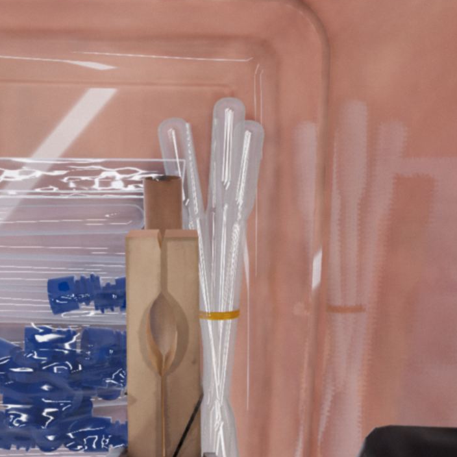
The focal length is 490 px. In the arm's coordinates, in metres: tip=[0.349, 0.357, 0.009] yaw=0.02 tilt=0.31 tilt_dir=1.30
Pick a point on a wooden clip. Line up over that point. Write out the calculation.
Wooden clip: at (156, 268)
Spot straight below the gripper: (155, 333)
Offset right in the image: about -0.002 m
Offset up in the image: about 0.045 m
Image right, in the arm's axes = (cos(yaw), sin(yaw)) = (cos(0.02), sin(0.02)) = (1.000, 0.020)
Image up, in the arm's axes = (-sin(yaw), cos(yaw)) = (-0.020, 1.000)
Move = offset right * image right + offset up * image up = -0.002 * (1.000, 0.020) + 0.045 * (-0.020, 1.000) = (-0.003, 0.045) m
New position = tip + move = (0.349, 0.357) + (-0.003, 0.045) = (0.346, 0.402) m
Distance to move = sqrt((-0.003)^2 + 0.045^2) = 0.045 m
Lined up before moving (within 0.02 m)? 0.045 >= 0.02, so no
